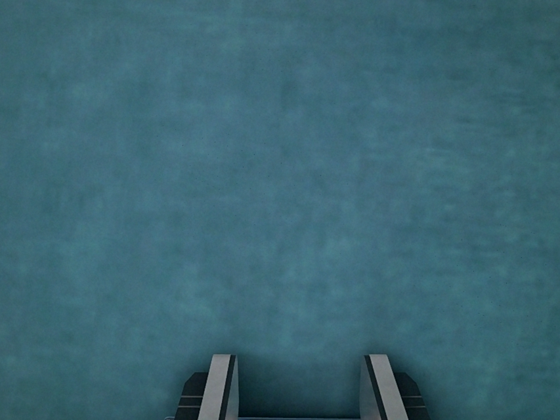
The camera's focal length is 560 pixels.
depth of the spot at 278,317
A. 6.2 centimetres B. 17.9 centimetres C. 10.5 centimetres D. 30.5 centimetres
B

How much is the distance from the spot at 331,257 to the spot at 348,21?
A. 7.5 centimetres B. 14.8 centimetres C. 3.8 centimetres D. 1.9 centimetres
A

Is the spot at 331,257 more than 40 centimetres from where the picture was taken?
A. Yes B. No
B

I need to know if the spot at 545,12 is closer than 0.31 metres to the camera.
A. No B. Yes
B

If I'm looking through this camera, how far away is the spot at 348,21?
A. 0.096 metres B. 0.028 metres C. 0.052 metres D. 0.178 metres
D

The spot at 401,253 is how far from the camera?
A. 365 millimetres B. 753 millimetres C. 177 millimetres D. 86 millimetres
C

